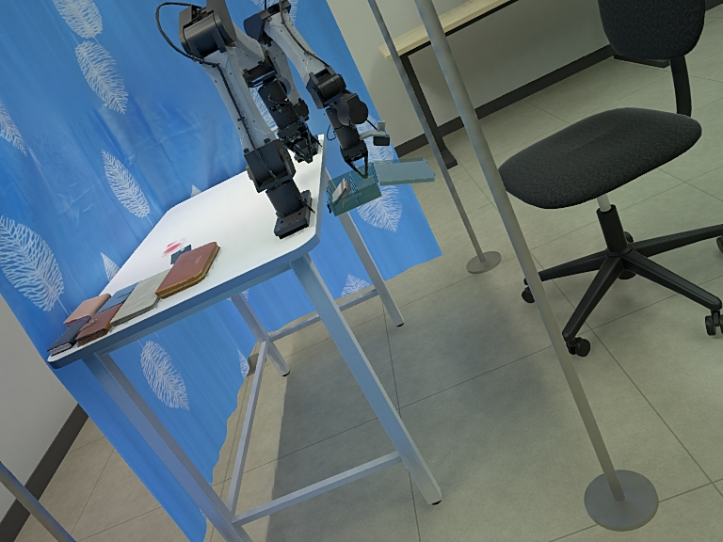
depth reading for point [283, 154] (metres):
1.19
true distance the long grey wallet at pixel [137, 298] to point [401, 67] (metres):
1.23
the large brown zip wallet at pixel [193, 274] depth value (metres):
1.17
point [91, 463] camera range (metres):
2.37
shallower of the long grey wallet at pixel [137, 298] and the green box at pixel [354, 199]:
long grey wallet
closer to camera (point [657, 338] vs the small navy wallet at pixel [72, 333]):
small navy wallet at pixel [72, 333]
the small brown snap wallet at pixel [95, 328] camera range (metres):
1.16
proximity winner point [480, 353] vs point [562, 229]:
point [480, 353]
